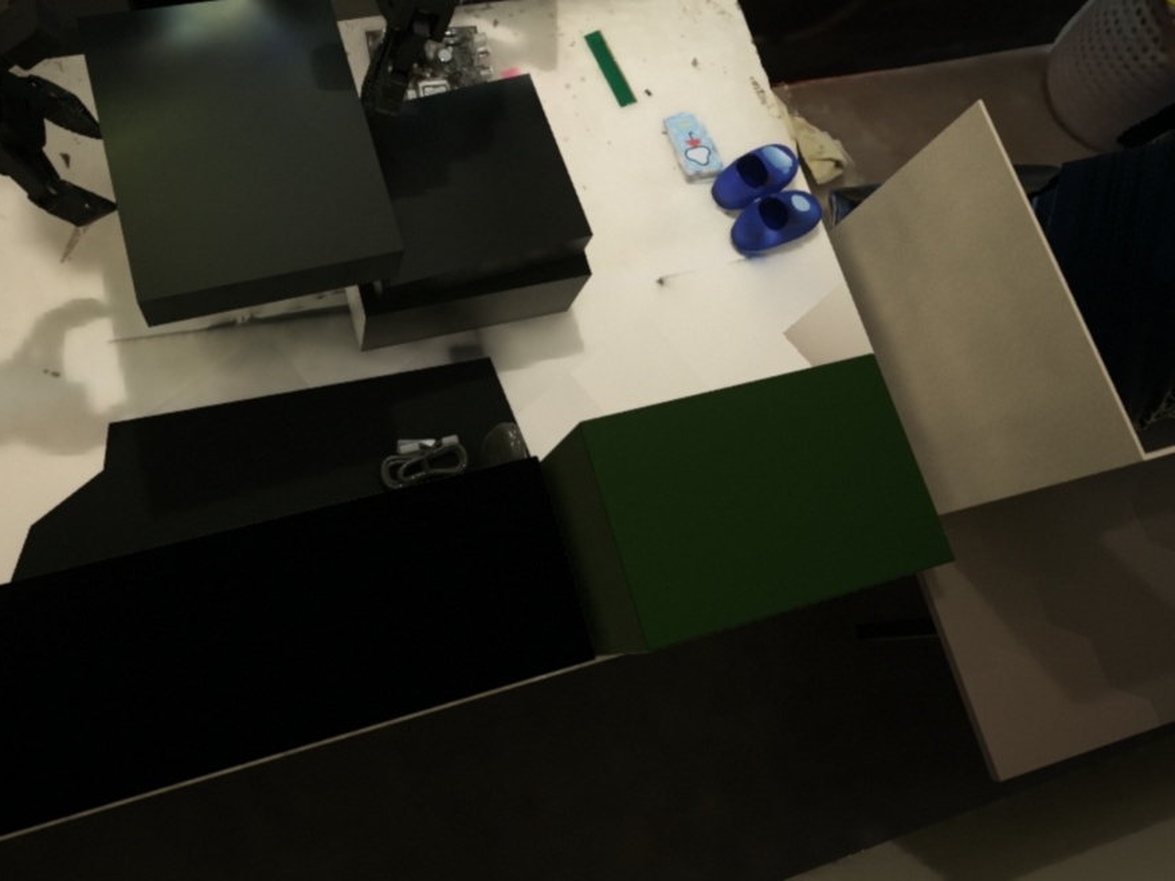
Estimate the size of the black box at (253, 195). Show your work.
Real span ≈ 34.0 cm
Opposite edges: (211, 1), (276, 301)
Span in the image = √((276 - 211)² + (301 - 1)²) = 307 px
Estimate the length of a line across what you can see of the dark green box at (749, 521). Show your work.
Real span ≈ 19.8 cm
Opposite edges: (710, 390), (777, 613)
Span in the image = √((777 - 710)² + (613 - 390)²) = 233 px
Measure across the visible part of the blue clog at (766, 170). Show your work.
Real span ≈ 14.1 cm
Opposite edges: (713, 197), (796, 155)
Span in the image = √((796 - 713)² + (197 - 155)²) = 93 px
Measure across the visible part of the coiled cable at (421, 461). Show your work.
Real span ≈ 11.0 cm
Opposite edges: (381, 471), (465, 451)
Span in the image = √((465 - 381)² + (471 - 451)²) = 86 px
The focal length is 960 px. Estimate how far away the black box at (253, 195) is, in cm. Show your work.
Depth = focal length · real span / span in the image = 960 · 34.0 / 307 = 106.3 cm
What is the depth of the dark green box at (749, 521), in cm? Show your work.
Depth = focal length · real span / span in the image = 960 · 19.8 / 233 = 81.6 cm
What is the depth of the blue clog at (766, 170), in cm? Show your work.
Depth = focal length · real span / span in the image = 960 · 14.1 / 93 = 145.5 cm
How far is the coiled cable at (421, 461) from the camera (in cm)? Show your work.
Depth = focal length · real span / span in the image = 960 · 11.0 / 86 = 122.8 cm
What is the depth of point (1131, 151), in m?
1.133
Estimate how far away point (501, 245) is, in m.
1.133
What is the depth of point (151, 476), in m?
1.167
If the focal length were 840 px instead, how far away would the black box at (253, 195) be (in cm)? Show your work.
Depth = focal length · real span / span in the image = 840 · 34.0 / 307 = 93.0 cm
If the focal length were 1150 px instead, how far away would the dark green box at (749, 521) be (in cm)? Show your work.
Depth = focal length · real span / span in the image = 1150 · 19.8 / 233 = 97.7 cm
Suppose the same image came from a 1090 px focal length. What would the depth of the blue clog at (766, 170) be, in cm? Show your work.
Depth = focal length · real span / span in the image = 1090 · 14.1 / 93 = 165.3 cm
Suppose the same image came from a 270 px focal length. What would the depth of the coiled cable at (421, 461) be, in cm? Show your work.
Depth = focal length · real span / span in the image = 270 · 11.0 / 86 = 34.5 cm
